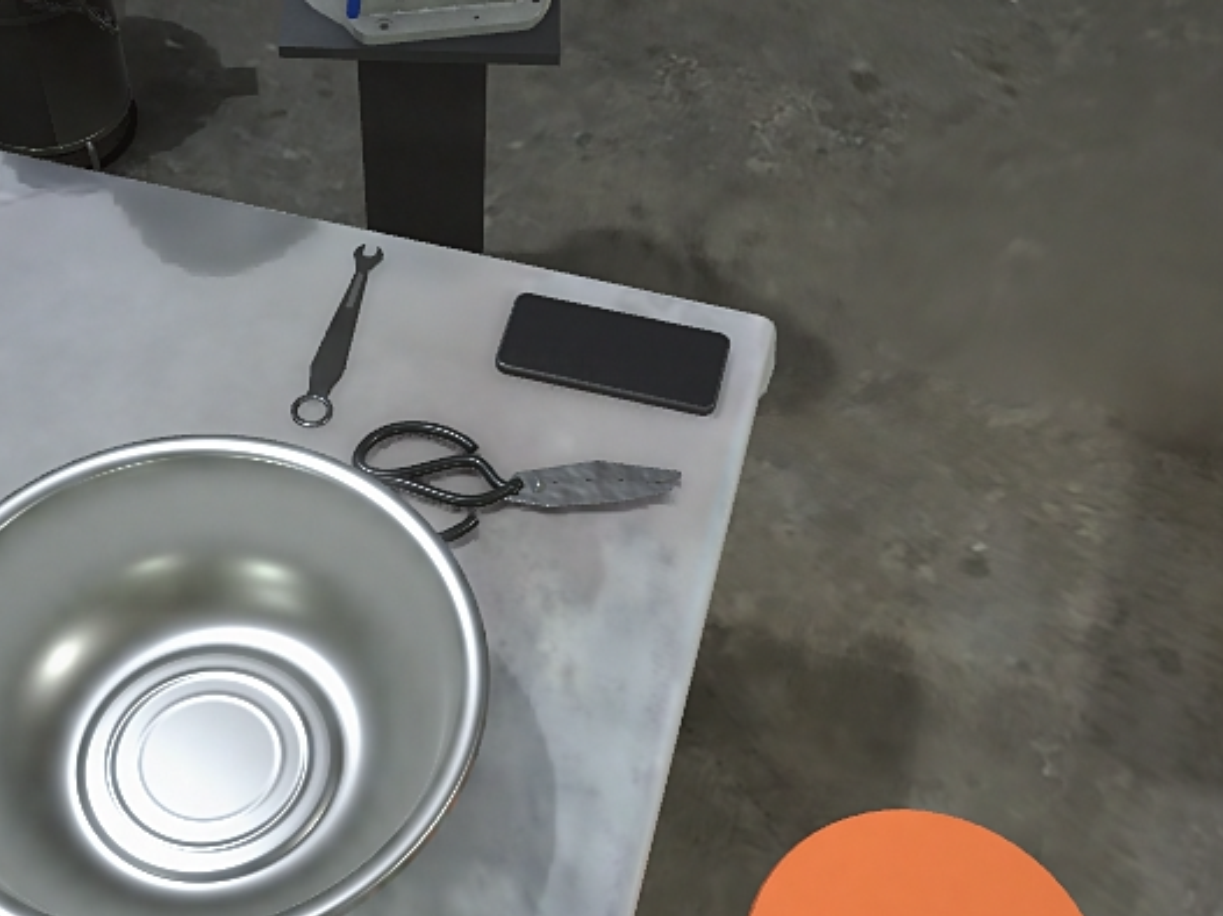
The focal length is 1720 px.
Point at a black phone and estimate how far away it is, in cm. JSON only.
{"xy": [528, 338], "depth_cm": 127.7}
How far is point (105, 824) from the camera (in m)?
1.058
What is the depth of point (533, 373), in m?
1.260
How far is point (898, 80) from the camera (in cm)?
217.0
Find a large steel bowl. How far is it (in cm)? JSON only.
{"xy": [219, 640], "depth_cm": 113.6}
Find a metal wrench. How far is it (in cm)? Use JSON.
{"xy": [335, 363], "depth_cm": 126.7}
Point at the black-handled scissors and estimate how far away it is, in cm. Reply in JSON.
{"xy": [610, 477], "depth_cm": 121.2}
